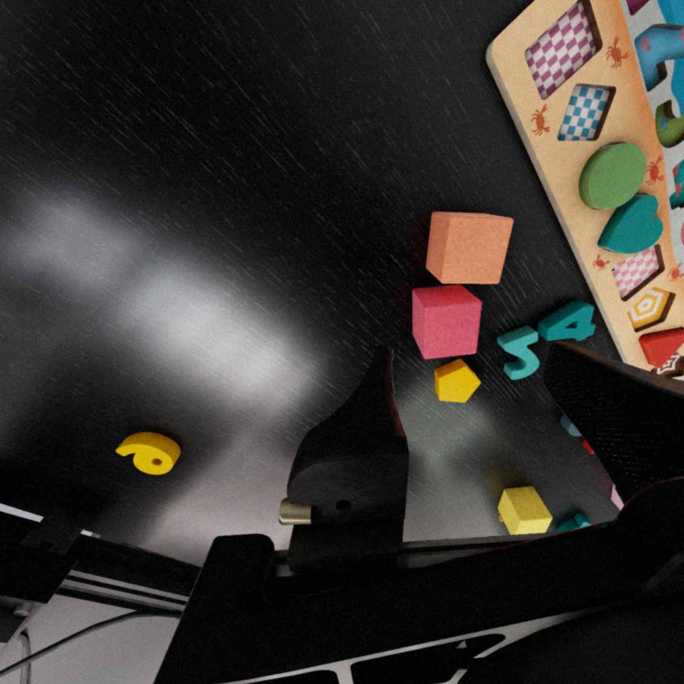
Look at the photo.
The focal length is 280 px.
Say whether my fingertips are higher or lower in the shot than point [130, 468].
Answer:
higher
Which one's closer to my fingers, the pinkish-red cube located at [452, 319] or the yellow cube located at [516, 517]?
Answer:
pinkish-red cube
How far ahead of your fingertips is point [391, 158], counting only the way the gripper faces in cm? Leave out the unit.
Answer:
8.0
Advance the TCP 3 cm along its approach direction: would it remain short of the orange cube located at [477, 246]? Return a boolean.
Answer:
true
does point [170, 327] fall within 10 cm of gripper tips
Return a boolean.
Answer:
false
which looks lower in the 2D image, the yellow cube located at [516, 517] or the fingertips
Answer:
the yellow cube located at [516, 517]
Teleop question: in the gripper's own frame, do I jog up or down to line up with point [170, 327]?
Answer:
down
